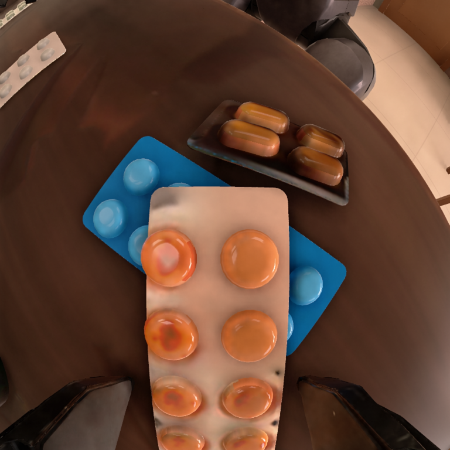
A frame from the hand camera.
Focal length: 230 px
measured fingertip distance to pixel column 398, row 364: 3 inches
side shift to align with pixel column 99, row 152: 2 inches left
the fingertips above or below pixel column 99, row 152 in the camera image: below
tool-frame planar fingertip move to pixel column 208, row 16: 0 inches left; 7 inches up
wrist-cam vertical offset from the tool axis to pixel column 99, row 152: 3 inches up
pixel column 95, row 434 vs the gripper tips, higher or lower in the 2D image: lower
